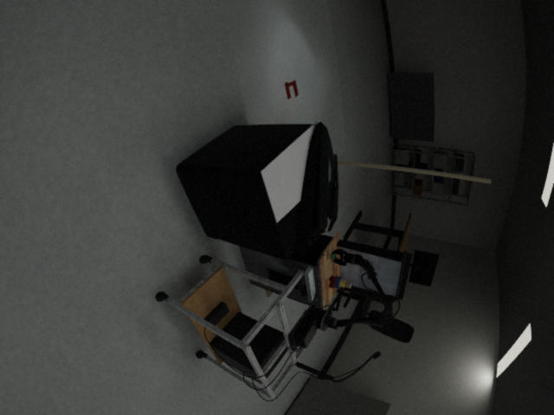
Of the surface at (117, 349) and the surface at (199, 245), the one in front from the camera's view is the surface at (117, 349).
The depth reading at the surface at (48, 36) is 51 cm.
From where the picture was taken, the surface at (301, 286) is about 137 cm away.
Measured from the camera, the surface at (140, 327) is 102 cm away.
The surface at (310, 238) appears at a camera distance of 109 cm.
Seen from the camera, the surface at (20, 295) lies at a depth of 57 cm.
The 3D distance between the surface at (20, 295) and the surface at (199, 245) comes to 88 cm.
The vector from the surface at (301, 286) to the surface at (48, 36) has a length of 160 cm.
